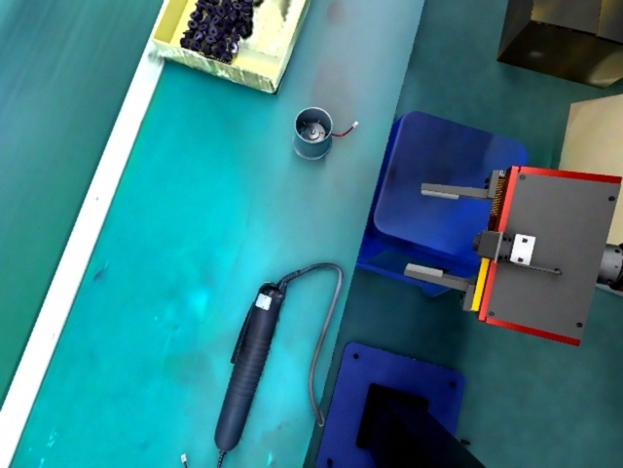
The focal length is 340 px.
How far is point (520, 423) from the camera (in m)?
1.148
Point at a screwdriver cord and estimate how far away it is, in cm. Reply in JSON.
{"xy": [319, 419], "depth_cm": 44.2}
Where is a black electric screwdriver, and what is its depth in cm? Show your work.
Pixel: (229, 438)
Edges: (219, 450), (273, 283)
Size in the image = √((273 − 219)² + (450 − 283)²) = 176 px
Actual size ≈ 20.8 cm
Distance = focal length × actual size / size in the image = 340 × 20.8 / 176 = 40.2 cm
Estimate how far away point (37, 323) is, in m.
0.457
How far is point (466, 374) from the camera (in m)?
1.168
